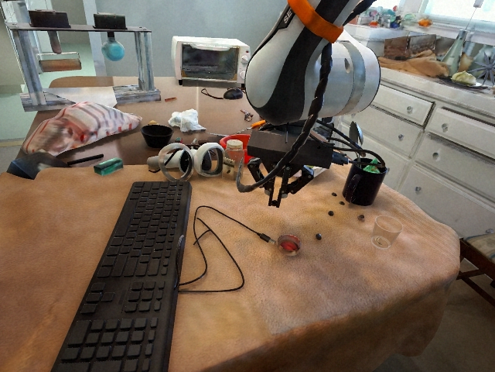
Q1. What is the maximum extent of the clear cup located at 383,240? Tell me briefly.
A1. The span of the clear cup located at 383,240 along its longest direction is 6.8 centimetres.

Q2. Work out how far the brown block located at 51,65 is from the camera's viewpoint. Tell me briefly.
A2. Measured from the camera, the brown block located at 51,65 is 97.7 centimetres away.

